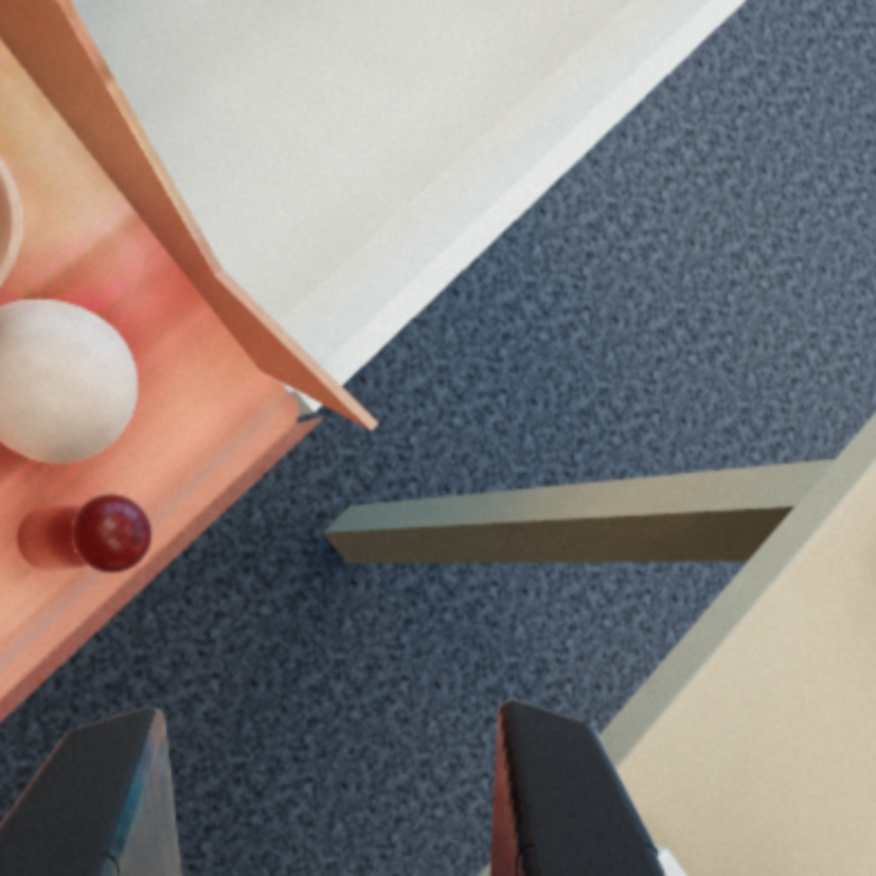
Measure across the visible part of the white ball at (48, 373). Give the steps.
True size ≈ 3.8 cm
Endpoints: (48, 300), (48, 463)
Apparent size = 463 - 300 = 163 px
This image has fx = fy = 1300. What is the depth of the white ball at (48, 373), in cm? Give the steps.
Distance from the camera = focal length * true size / apparent size = 1300 * 3.8 / 163 = 30.3 cm
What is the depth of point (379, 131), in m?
0.518
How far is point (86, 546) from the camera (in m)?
0.274
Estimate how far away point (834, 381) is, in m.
1.174
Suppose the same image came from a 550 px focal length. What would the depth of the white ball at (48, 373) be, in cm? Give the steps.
Distance from the camera = focal length * true size / apparent size = 550 * 3.8 / 163 = 12.8 cm
